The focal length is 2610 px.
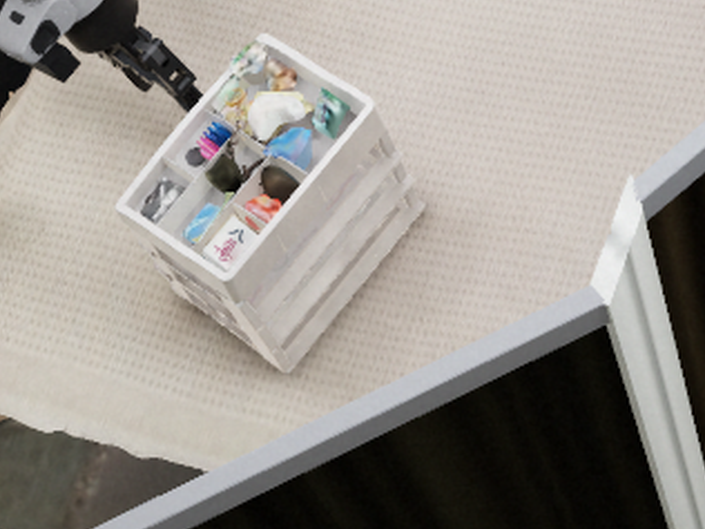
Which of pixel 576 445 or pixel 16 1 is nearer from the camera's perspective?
pixel 576 445

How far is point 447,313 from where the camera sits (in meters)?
2.48

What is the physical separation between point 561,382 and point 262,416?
41.56 inches

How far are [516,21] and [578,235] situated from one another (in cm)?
23.9

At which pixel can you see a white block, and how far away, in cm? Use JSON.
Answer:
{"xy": [235, 246], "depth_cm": 228.3}

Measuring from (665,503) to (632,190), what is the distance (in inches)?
14.93

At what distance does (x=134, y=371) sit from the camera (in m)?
2.52

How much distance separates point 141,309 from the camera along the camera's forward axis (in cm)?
254.3

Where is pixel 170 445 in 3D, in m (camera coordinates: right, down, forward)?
(-0.173, 0.172, 2.486)

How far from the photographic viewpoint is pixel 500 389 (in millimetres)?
1418

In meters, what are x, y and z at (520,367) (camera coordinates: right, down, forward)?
(0.090, 0.055, 1.399)

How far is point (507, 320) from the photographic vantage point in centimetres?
246.4

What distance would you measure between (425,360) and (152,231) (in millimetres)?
313

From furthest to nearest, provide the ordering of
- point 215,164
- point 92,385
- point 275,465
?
1. point 92,385
2. point 215,164
3. point 275,465

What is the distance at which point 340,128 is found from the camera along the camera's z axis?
92.94 inches

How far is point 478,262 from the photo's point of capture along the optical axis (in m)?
2.49

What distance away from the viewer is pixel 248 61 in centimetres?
236.0

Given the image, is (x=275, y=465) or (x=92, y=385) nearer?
(x=275, y=465)
